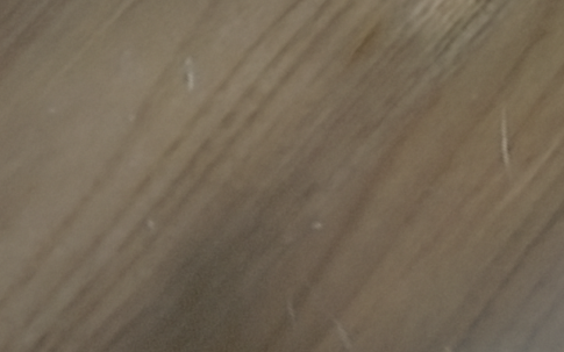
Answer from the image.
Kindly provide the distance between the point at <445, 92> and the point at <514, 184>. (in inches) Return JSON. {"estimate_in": 1.2}
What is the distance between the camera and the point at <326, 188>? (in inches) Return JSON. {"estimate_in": 9.5}
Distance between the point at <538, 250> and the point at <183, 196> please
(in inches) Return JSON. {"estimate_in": 3.8}
